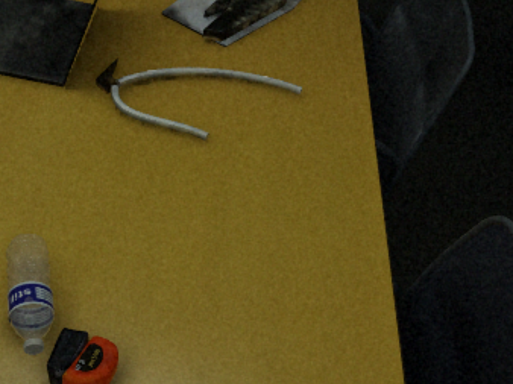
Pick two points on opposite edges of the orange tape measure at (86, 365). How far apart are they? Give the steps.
Physical span ~ 8.7 cm
Edges: (51, 353), (113, 375)
Span in the image = sqrt((113 - 51)**2 + (375 - 353)**2) = 66 px
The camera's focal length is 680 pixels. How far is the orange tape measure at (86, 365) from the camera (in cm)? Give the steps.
Depth = focal length * physical span / span in the image = 680 * 8.7 / 66 = 89.6 cm
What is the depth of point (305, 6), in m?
1.70
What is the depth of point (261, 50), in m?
1.54
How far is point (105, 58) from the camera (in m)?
1.43
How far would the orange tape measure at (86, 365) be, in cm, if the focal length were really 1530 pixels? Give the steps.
Depth = focal length * physical span / span in the image = 1530 * 8.7 / 66 = 201.7 cm
